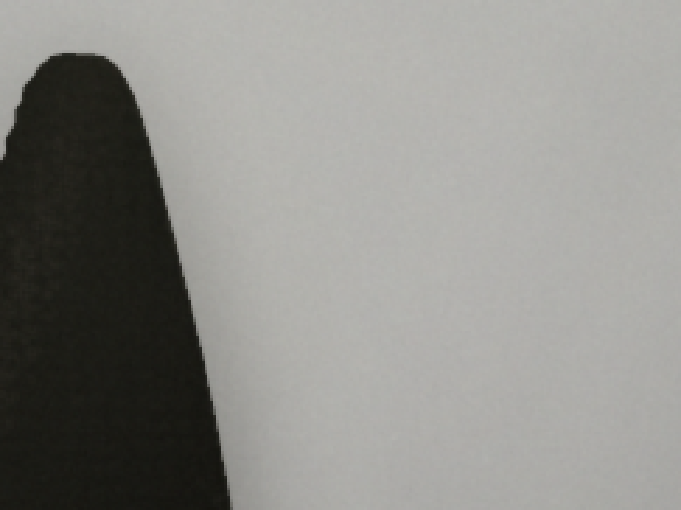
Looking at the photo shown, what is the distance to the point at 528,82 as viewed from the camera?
795mm

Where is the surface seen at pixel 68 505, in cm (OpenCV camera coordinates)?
(-3.5, 3.2, 73.4)

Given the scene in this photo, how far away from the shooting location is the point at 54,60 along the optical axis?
75.7 centimetres

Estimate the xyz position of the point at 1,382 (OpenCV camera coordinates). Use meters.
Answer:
(-0.044, 0.017, 0.739)

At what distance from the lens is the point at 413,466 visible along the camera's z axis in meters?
0.757

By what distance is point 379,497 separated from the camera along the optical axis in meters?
0.754

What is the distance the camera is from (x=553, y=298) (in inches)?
30.51

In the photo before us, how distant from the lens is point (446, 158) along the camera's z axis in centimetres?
78.6

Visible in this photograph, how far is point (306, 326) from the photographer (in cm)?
76.8

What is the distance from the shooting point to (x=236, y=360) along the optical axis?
76.4 centimetres

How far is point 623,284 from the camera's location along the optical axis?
77.7cm
